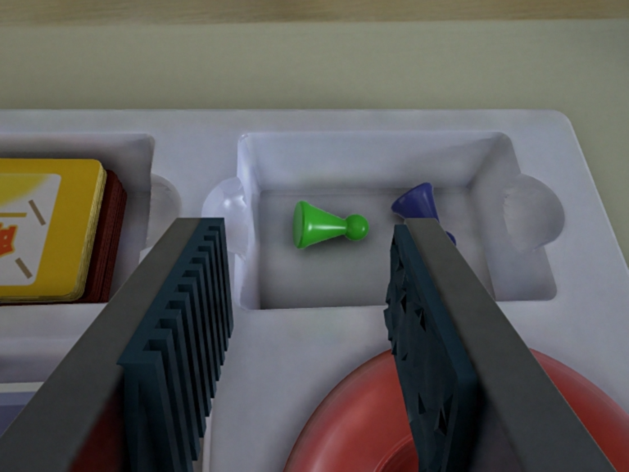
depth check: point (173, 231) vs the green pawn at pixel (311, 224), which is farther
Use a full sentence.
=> Depth comparison of point (173, 231) and the green pawn at pixel (311, 224): the farther is the green pawn at pixel (311, 224).
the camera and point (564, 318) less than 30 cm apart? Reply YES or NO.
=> YES.
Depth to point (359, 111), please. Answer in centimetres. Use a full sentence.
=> The distance between the lens and point (359, 111) is 16.1 cm.
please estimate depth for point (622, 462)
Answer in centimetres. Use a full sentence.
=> The camera sees point (622, 462) at a depth of 11.6 cm.
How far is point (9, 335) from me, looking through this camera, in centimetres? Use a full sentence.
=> Relative to the camera, point (9, 335) sits at a depth of 11.9 cm.
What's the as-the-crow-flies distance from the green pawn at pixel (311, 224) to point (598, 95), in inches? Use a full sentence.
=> The estimated distance from point (598, 95) to the green pawn at pixel (311, 224) is 6.2 in.
